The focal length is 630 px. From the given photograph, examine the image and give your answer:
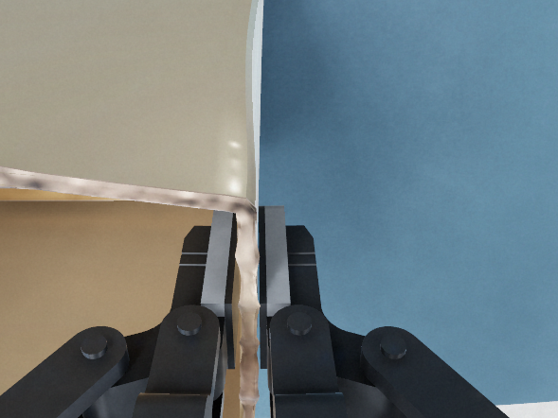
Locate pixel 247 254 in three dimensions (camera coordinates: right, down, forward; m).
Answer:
(-0.006, 0.009, 0.123)

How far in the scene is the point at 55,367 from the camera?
11.8 cm

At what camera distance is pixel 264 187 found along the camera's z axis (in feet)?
1.149

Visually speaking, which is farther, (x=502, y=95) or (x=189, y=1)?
(x=502, y=95)

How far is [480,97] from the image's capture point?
31.7 centimetres

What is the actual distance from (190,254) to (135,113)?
0.038 meters

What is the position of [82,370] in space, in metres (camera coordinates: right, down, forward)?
(-0.037, 0.030, 0.118)

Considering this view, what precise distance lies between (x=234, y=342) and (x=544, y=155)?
0.254 metres

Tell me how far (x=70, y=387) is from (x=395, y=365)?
6.1 cm

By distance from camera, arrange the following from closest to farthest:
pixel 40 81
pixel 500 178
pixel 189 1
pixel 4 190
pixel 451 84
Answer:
pixel 40 81, pixel 189 1, pixel 4 190, pixel 451 84, pixel 500 178

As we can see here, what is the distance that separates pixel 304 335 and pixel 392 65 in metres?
0.209

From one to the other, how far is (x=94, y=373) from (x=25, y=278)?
16.6 cm

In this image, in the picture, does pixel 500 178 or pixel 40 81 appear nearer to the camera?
pixel 40 81

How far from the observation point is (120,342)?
0.404ft

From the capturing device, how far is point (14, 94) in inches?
5.39

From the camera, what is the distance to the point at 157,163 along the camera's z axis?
12.0cm

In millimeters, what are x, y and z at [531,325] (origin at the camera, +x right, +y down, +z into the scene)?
(169, 78, 425)

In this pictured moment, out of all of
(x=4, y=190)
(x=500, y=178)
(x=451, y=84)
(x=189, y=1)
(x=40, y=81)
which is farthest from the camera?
(x=500, y=178)

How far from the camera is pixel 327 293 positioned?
0.404 metres

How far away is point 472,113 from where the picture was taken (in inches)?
12.70

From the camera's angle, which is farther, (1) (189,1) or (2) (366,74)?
(2) (366,74)

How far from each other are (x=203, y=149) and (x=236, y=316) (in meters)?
0.045

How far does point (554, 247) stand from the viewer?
38.1 cm
